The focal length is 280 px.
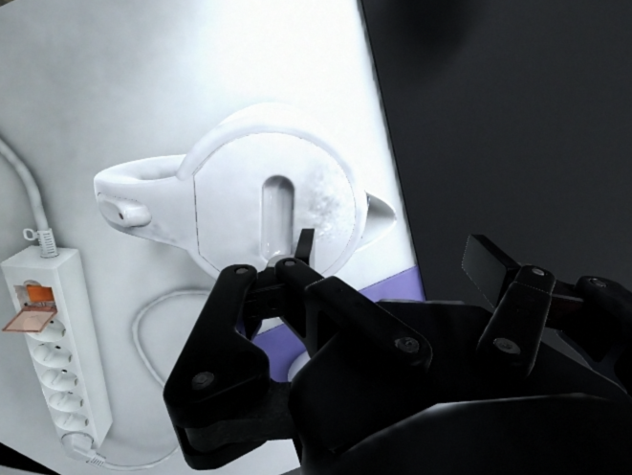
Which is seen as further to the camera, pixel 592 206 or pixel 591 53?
pixel 592 206

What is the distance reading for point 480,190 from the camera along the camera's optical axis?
1.152 ft

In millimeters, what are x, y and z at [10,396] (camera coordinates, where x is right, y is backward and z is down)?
(-437, -416, 229)

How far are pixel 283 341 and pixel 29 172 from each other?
357mm

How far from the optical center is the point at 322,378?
2.71 inches

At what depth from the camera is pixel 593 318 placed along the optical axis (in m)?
0.10

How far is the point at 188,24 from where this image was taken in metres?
0.25

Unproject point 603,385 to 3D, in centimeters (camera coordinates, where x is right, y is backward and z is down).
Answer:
(7.1, -6.6, 3.6)

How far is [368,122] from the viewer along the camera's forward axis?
0.31 metres

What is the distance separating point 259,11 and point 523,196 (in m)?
0.38

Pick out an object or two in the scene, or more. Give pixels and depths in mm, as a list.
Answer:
- extension cord cable (1,148): 273 mm
- kettle cable (156,301): 369 mm
- white extension cord (59,330): 349 mm

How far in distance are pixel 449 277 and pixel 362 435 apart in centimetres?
40.0

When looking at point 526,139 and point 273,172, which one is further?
point 526,139

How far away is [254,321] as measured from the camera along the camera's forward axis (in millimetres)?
115

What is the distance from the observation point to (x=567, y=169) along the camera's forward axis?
353 millimetres

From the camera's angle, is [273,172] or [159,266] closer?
[273,172]

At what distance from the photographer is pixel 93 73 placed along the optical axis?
26.2 cm

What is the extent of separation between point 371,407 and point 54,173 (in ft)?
1.24
